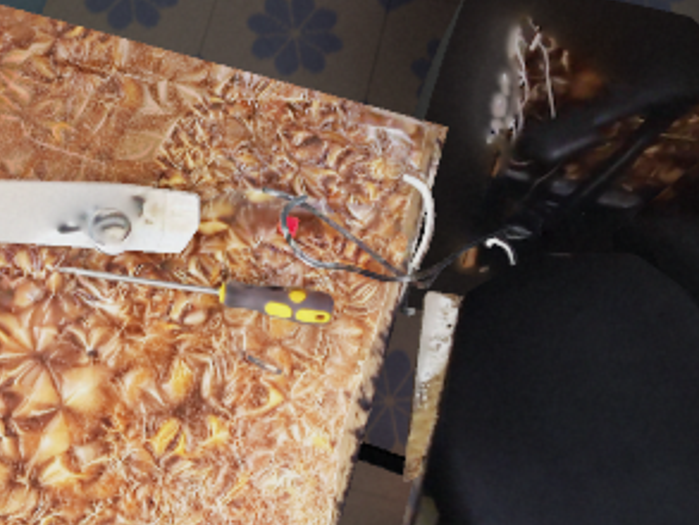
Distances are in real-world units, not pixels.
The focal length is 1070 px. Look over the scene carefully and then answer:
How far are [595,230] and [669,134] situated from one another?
0.645 feet

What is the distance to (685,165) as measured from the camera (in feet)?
5.896

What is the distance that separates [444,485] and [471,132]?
55.8 centimetres

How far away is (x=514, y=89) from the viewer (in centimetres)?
166.0

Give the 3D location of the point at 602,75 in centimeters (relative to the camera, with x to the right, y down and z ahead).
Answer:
(39.4, -29.3, 171.1)

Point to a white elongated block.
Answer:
[44,220]

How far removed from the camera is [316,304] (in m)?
0.963

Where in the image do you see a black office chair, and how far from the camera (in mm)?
[631,394], 1393 mm

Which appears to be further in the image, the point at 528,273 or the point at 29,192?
the point at 528,273

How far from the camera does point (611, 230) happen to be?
5.799 feet

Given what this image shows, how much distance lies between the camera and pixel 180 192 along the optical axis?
100.0 centimetres

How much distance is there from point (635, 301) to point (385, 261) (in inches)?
22.16

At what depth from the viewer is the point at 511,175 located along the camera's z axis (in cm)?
165.1

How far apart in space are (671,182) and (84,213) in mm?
1138

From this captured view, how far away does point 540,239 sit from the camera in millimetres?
1687

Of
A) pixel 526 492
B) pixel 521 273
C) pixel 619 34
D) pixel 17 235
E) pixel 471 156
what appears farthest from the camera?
pixel 619 34

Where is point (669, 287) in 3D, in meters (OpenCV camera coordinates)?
(0.426, 0.033, 1.469)

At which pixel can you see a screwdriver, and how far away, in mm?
[282,299], 961 mm

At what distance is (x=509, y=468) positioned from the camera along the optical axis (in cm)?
132.8

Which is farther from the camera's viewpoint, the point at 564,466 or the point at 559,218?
the point at 559,218
